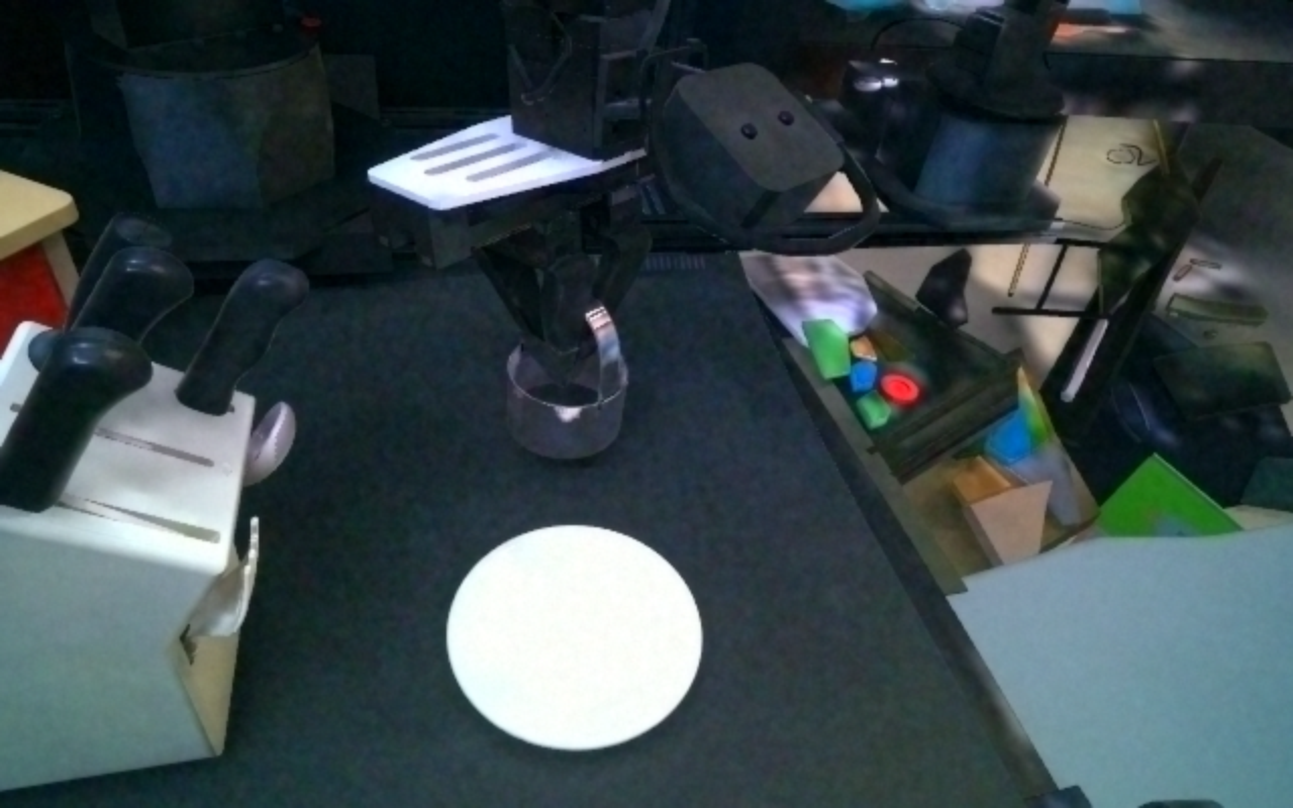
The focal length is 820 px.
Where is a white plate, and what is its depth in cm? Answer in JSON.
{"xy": [580, 649], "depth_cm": 32.1}
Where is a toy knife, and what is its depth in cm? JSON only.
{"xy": [33, 451], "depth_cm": 17.8}
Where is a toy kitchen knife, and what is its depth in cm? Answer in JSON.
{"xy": [144, 283], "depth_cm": 19.4}
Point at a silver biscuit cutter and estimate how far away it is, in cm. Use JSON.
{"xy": [578, 427], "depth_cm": 36.5}
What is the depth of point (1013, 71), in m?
0.587
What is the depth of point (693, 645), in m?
0.319
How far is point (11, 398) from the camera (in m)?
0.208
